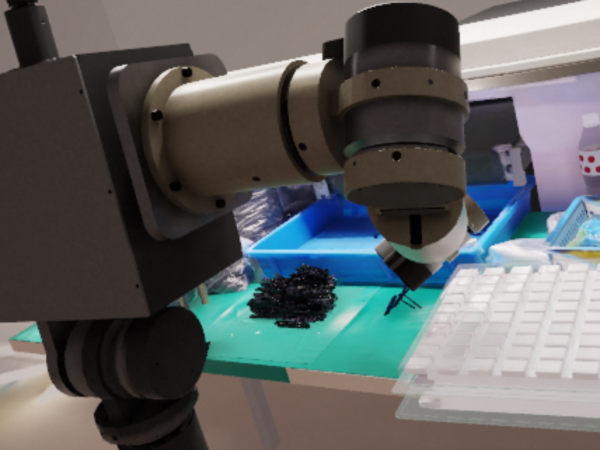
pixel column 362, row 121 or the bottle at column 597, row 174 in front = Pixel column 362, row 121
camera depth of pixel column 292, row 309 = 1.24 m
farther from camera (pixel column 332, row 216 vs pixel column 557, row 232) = Pixel column 332, row 216
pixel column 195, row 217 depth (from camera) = 0.71 m
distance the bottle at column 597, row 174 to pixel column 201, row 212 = 0.85 m
